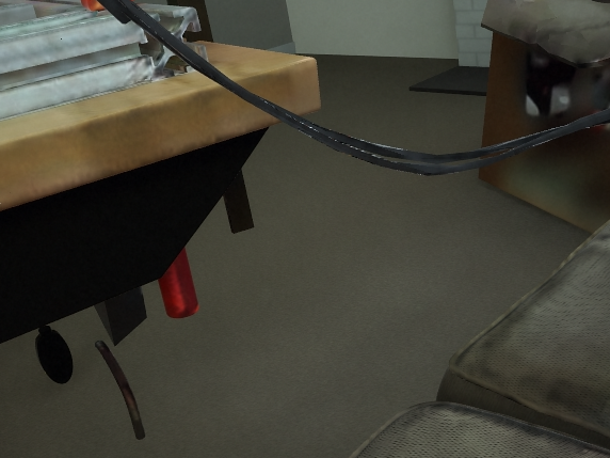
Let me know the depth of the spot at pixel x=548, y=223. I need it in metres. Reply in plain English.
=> It's 1.92 meters away.
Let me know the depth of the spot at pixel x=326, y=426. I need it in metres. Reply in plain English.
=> It's 1.32 meters away.
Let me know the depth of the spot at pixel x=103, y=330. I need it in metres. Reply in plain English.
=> It's 1.81 meters away.
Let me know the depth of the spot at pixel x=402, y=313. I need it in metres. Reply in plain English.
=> It's 1.63 meters away.
